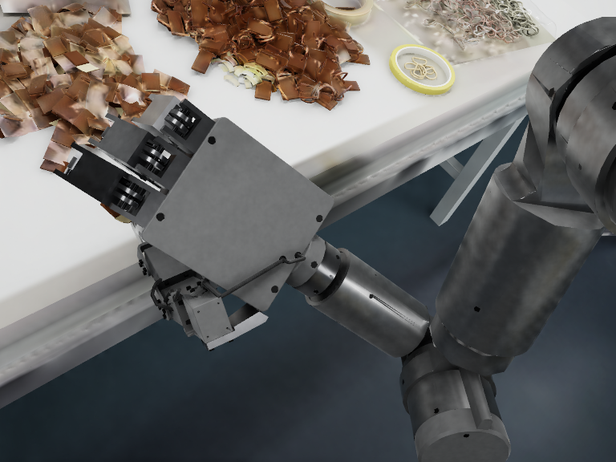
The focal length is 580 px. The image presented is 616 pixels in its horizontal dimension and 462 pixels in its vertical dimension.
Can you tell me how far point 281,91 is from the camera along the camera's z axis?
2.156 feet

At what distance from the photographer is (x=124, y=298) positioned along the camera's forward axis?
0.511 m

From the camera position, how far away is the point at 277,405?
122.2 cm

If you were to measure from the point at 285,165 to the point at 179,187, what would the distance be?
7.3cm

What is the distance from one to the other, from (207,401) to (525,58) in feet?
2.870

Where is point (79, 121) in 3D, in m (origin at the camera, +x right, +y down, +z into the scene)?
(-0.216, -0.103, 0.543)

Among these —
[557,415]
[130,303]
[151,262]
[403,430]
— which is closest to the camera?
[151,262]

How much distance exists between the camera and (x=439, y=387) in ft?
1.380

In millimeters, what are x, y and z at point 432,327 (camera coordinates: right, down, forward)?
(92, 71, 425)

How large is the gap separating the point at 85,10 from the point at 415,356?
0.525m

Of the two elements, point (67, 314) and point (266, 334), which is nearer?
point (67, 314)

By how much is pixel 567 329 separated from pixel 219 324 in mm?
1393

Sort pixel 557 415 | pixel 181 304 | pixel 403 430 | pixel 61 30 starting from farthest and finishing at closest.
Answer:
pixel 557 415 → pixel 403 430 → pixel 61 30 → pixel 181 304

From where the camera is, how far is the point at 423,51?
787 mm

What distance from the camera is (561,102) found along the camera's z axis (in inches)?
11.61

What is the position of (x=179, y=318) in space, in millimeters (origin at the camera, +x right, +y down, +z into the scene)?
(-92, 63, 412)

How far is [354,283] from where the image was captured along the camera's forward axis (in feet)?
1.370

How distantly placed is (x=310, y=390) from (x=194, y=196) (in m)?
0.967

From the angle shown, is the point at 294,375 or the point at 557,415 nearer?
the point at 294,375

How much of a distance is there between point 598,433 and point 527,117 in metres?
1.114

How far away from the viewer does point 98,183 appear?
1.200 feet

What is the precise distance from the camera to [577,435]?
1358 mm

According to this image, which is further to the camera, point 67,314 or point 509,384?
point 509,384
